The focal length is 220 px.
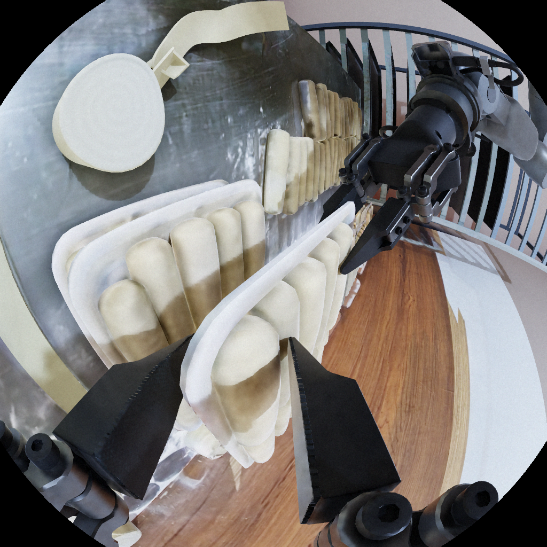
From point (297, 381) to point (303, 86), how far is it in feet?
1.088

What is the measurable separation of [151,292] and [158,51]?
142 millimetres

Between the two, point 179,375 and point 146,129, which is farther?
point 146,129

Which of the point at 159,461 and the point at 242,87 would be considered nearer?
the point at 242,87

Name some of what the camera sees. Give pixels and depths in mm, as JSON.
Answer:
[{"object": "long cream strip", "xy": [180, 42], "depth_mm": 79}, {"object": "thick white disc", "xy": [87, 122], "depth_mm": 54}]

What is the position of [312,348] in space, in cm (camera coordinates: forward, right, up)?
(12.1, 2.2, -4.3)

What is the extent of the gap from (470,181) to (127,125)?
873 millimetres

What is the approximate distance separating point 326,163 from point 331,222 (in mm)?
308

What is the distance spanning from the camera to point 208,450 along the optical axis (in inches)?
8.58

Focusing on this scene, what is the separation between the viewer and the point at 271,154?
21.5cm

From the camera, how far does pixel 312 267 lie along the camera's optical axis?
9.0 cm

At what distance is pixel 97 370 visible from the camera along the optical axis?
0.116 m

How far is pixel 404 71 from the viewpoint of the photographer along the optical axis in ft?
2.088

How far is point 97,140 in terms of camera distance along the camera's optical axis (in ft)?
0.202

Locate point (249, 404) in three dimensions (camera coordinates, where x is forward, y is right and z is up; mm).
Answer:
(60, -7, -41)

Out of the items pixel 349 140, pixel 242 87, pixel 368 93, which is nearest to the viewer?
pixel 242 87

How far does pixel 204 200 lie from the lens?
4.40 inches

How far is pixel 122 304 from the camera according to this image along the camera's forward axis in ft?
0.256
